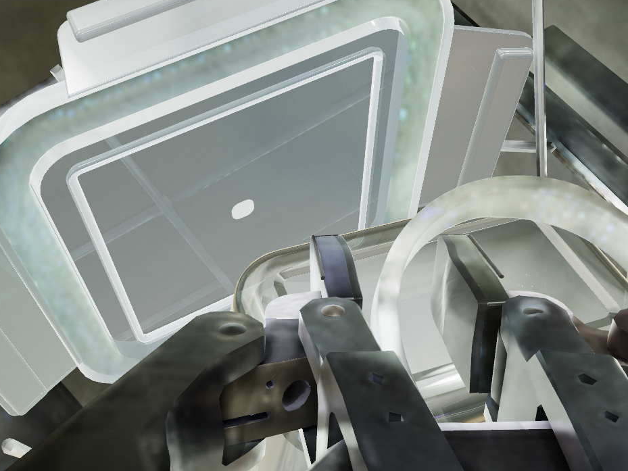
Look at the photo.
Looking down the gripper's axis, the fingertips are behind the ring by 0.042m.
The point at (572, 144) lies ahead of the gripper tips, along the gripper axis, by 0.090m.
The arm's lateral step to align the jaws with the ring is 0.064m right.
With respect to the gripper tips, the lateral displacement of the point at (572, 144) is 0.083m right.
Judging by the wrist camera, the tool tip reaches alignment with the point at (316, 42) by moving up.
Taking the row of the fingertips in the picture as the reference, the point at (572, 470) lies below it.
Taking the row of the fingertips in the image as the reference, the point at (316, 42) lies above it.
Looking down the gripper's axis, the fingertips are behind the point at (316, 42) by 0.042m.
